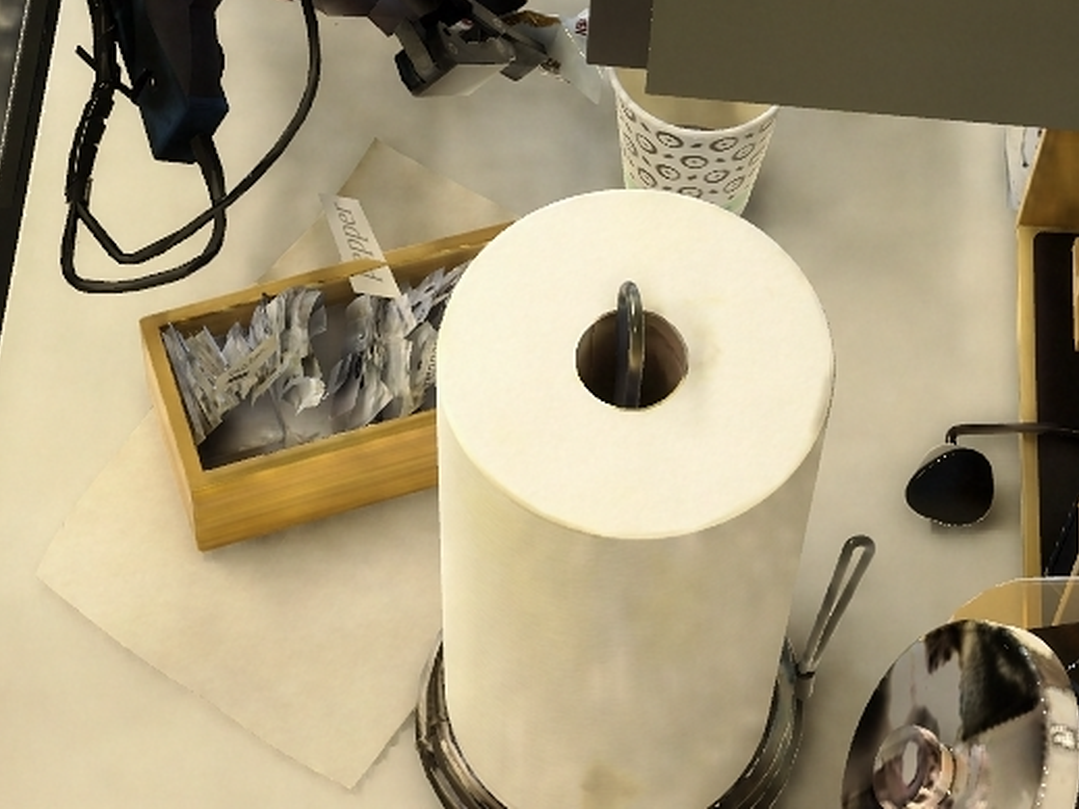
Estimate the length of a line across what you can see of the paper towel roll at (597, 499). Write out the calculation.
Physical size ≈ 13.9 cm
Edges: (439, 499), (812, 499)
Size in the image = 812 - 439 = 373 px
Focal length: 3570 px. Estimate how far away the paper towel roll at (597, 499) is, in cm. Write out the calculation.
Depth = focal length · physical size / size in the image = 3570 · 13.9 / 373 = 133.0 cm
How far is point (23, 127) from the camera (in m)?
1.752
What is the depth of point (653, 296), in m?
1.299
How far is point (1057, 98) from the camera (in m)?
1.006
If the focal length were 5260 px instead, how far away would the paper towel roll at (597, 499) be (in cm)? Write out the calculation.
Depth = focal length · physical size / size in the image = 5260 · 13.9 / 373 = 196.0 cm
